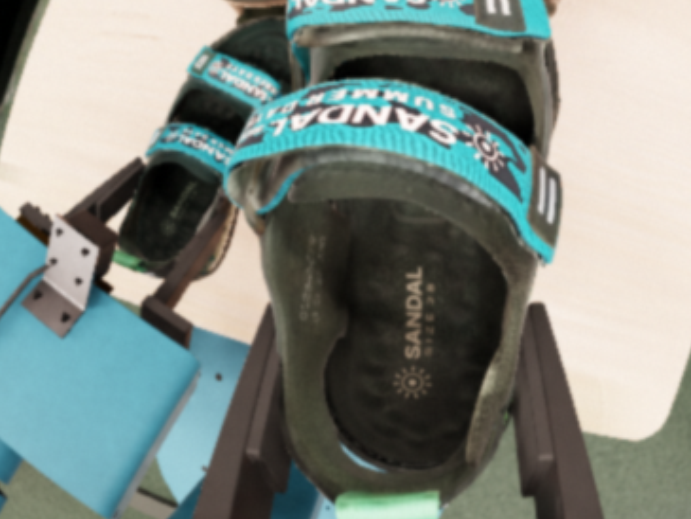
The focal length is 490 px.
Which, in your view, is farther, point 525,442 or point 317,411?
point 317,411

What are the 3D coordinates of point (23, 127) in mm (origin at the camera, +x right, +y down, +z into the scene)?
(-386, -152, 480)

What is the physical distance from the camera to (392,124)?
0.263 ft

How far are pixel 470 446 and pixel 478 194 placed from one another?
5.0 cm

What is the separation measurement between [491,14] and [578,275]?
351 mm

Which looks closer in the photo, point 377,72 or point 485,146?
point 485,146

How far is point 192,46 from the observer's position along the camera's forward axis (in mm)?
443

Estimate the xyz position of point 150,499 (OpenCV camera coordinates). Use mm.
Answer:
(-540, 619, 1123)

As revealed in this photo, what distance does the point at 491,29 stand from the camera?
0.342 ft

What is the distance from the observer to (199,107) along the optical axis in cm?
30.1

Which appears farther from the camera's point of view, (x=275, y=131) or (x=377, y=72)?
(x=377, y=72)

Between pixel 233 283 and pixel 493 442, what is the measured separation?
0.375m

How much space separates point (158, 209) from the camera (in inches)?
12.13

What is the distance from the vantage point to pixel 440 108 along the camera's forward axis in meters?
0.083

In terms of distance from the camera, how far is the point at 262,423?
0.097m

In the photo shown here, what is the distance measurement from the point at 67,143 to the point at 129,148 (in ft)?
0.295

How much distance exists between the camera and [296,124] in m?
0.086
